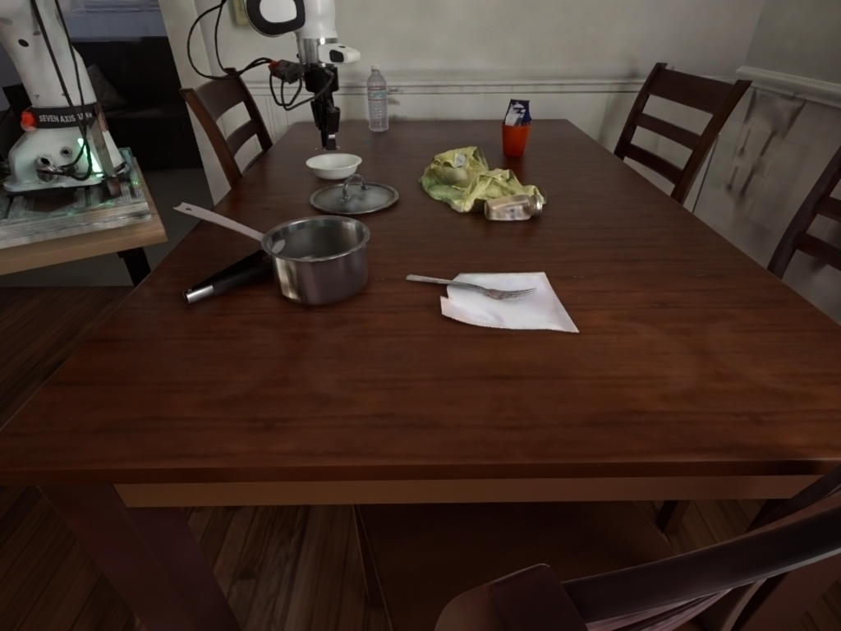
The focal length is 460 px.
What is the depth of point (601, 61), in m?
1.598
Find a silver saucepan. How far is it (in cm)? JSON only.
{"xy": [320, 272], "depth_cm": 63.2}
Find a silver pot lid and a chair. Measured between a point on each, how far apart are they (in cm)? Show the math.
Silver pot lid: pixel (363, 196), depth ≈ 99.9 cm
Chair: pixel (710, 98), depth ≈ 125.4 cm
Gap across the image ≈ 96.4 cm
Depth gap = 125.4 - 99.9 = 25.5 cm
Total distance = sqrt(gap across the image^2 + depth gap^2) = sqrt(96.4^2 + 25.5^2) = 99.7 cm
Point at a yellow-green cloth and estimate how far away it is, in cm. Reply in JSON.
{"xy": [442, 177], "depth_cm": 107.4}
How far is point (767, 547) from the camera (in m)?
0.186
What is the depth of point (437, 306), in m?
0.662
